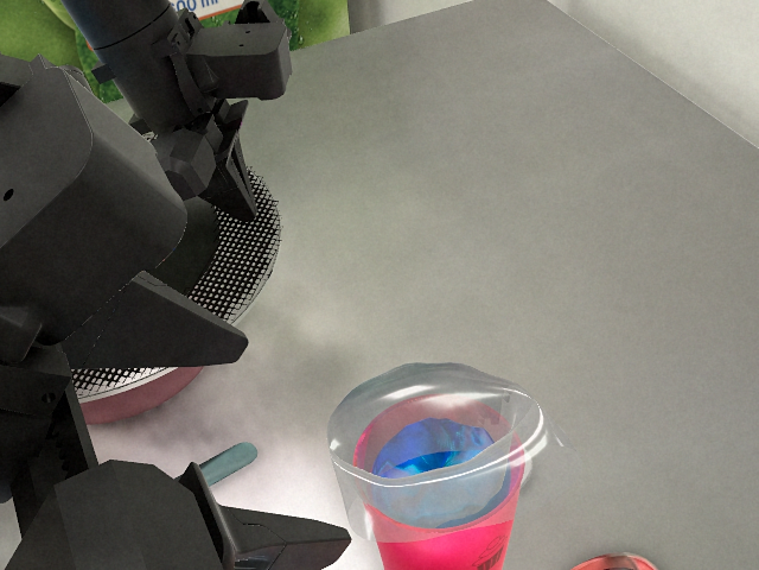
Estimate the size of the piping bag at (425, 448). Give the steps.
Actual size ~ 10.5 cm
Edges: (334, 469), (554, 421)
Size in the image = sqrt((554 - 334)**2 + (469 - 421)**2) = 225 px
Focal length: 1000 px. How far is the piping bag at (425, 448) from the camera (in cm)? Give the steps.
Depth = focal length * actual size / size in the image = 1000 * 10.5 / 225 = 46.7 cm
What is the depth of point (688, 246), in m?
0.813
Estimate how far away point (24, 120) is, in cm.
23.1
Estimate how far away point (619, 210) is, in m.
0.852
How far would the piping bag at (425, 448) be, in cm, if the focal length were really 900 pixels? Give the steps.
Depth = focal length * actual size / size in the image = 900 * 10.5 / 225 = 42.0 cm
